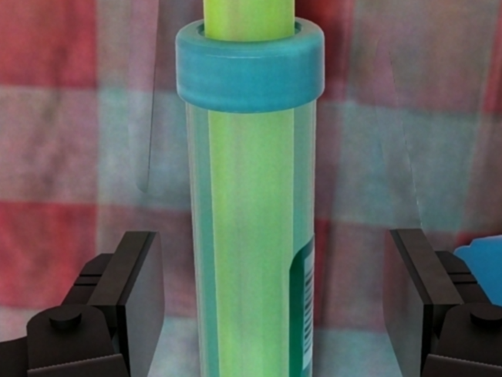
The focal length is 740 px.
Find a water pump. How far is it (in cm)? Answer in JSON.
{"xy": [264, 249], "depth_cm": 14.9}
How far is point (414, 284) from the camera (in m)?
0.126
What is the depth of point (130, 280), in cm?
13.1
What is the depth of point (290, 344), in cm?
16.1
